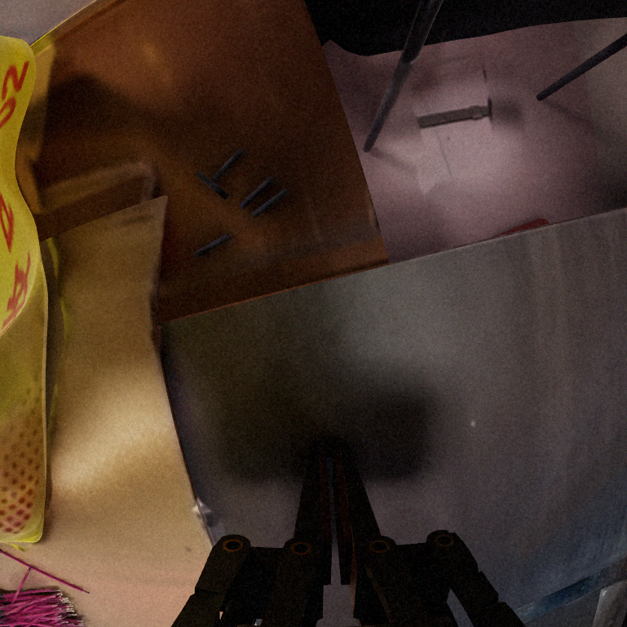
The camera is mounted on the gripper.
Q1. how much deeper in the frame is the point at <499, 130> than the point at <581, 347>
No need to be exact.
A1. approximately 0.69m

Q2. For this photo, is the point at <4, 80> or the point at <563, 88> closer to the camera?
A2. the point at <4, 80>

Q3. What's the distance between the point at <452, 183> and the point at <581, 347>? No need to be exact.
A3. approximately 0.81m

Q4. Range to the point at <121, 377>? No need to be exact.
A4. approximately 0.17m

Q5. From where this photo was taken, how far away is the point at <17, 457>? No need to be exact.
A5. approximately 0.15m

